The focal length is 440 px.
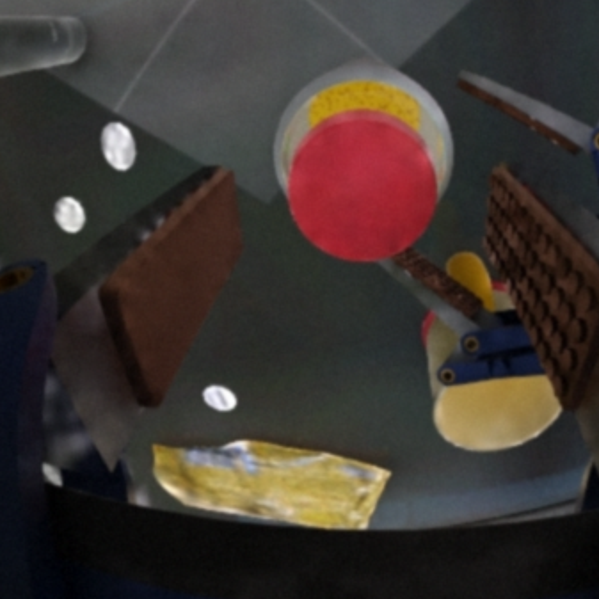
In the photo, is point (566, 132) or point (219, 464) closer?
point (566, 132)

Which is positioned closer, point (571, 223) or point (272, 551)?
point (272, 551)

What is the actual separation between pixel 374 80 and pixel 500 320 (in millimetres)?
118

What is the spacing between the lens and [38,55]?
0.681 feet

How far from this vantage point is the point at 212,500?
19.15 inches

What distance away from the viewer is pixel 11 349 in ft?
0.104

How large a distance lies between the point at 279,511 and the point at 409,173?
0.474 meters

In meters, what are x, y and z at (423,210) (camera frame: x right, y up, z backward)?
(0.030, 0.022, -0.104)

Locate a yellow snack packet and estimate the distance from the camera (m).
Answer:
[285,487], 0.454 m

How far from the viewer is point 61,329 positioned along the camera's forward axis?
4.4cm

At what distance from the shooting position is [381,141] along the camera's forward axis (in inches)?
3.79

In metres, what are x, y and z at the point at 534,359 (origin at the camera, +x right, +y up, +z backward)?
(0.089, -0.024, -0.152)

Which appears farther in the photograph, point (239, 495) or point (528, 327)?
point (239, 495)

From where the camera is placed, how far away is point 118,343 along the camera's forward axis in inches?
2.17

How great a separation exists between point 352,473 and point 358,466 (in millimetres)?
14

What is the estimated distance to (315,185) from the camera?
10.4 cm

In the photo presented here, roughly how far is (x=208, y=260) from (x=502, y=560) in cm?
7.2

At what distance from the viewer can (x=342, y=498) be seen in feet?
1.506
